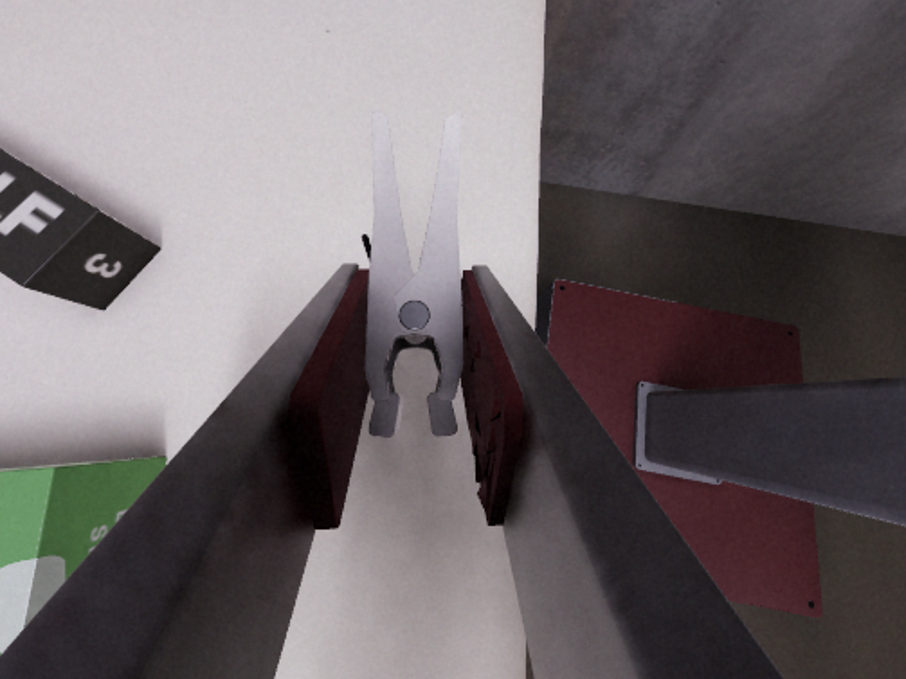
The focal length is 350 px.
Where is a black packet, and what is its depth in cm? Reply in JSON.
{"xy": [47, 249], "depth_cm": 14.3}
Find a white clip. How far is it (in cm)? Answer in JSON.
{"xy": [420, 303], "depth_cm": 6.7}
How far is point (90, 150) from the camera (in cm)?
19.7
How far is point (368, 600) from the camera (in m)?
0.15
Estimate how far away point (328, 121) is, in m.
0.21
